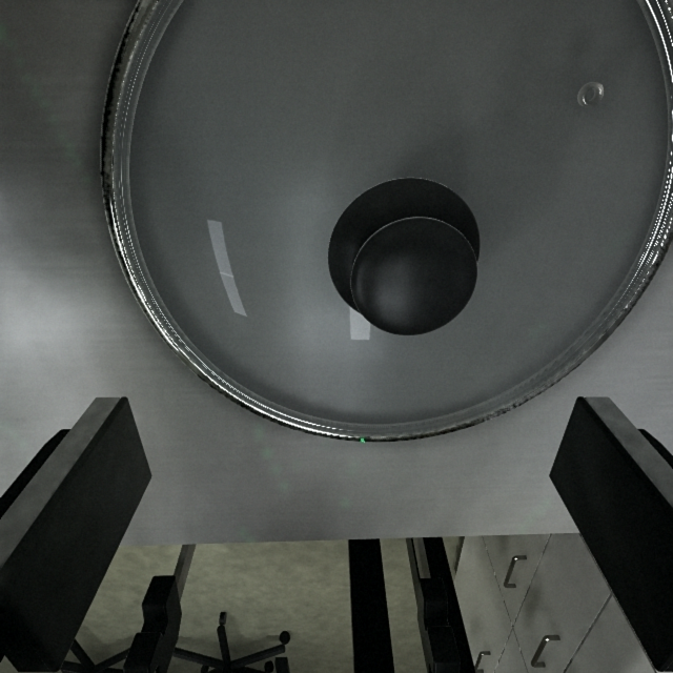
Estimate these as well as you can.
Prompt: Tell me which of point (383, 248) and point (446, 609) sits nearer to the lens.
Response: point (383, 248)

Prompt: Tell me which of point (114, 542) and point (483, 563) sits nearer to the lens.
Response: point (114, 542)

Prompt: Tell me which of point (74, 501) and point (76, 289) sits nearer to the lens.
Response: point (74, 501)

